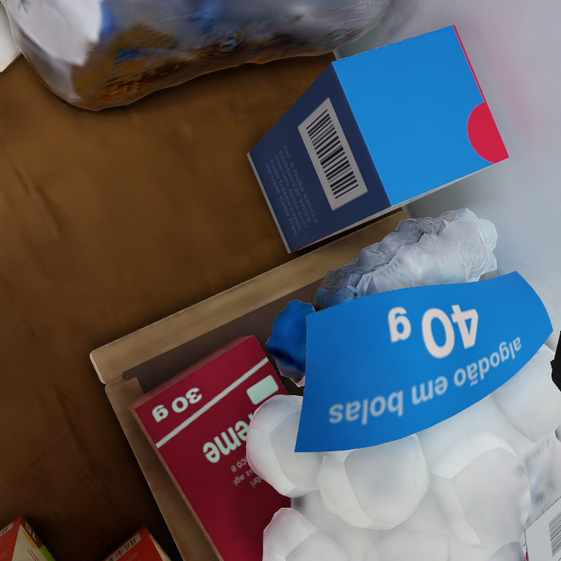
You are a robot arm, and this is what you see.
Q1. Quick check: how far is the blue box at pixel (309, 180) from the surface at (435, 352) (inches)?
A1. roughly 4.1 in

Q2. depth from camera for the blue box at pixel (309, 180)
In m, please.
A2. roughly 0.258 m

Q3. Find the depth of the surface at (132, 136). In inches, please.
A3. roughly 11.4 in

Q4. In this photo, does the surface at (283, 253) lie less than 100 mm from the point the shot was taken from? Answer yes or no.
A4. no

